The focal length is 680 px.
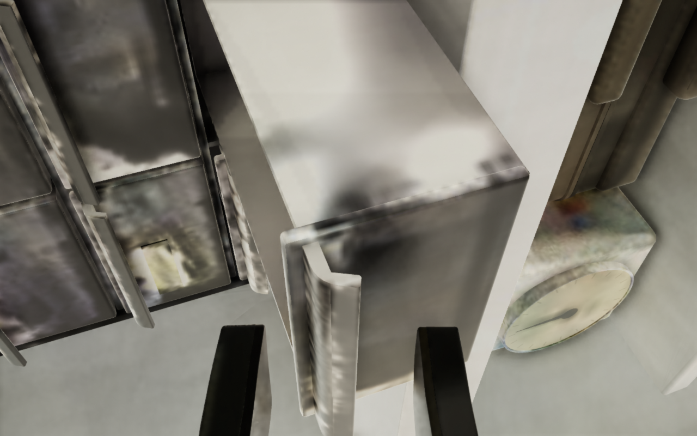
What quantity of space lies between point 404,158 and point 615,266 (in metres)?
0.42

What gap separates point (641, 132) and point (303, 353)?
38.2 centimetres

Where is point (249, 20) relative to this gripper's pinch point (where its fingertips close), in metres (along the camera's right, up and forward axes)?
(-0.019, 0.066, 0.010)

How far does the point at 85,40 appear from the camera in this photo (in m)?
0.16

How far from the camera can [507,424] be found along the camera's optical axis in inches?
20.56

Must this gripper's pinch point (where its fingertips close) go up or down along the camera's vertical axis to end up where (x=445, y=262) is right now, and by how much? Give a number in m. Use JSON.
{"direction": "up", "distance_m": 0.019}

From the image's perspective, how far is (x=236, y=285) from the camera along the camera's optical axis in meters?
0.27

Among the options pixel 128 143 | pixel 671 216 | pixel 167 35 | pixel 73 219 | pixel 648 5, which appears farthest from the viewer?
pixel 671 216

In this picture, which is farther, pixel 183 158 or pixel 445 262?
pixel 183 158

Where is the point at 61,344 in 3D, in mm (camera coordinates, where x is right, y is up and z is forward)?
(-239, -105, 562)

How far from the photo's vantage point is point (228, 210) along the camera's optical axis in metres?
0.23

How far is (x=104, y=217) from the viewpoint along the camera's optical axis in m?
0.20

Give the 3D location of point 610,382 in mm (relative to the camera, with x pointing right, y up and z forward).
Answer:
(211, -132, 544)

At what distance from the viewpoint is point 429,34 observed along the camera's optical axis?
0.439 feet

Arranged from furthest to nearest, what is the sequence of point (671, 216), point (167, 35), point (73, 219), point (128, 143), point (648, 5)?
point (671, 216), point (648, 5), point (73, 219), point (128, 143), point (167, 35)

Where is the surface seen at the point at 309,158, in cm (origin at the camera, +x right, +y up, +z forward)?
(-0.6, 1.0, 11.3)

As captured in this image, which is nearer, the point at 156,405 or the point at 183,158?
the point at 183,158

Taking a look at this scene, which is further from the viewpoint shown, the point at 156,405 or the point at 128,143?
the point at 156,405

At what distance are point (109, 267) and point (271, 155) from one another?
0.445 feet

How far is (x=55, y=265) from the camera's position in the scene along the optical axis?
218 mm

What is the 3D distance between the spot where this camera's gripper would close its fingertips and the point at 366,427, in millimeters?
287

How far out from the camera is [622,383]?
1.782ft

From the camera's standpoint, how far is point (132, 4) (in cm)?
15.9

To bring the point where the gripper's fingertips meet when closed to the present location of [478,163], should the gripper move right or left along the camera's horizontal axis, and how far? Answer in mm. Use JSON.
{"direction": "right", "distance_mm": 23}

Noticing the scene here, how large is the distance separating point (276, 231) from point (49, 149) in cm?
6.5
